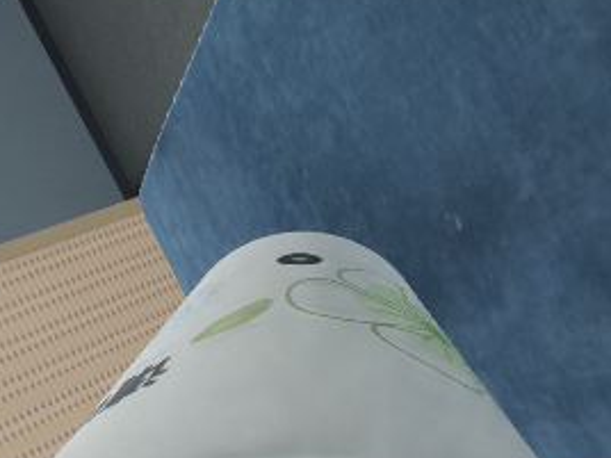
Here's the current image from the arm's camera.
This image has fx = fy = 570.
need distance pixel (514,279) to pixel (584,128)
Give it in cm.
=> 9.3 cm.
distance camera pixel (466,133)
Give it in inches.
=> 11.7 in.
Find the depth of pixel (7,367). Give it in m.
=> 1.007 m.
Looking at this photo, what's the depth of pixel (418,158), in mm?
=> 334 mm.
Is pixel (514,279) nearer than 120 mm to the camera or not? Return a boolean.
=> False
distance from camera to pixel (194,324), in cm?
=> 7.4 cm.
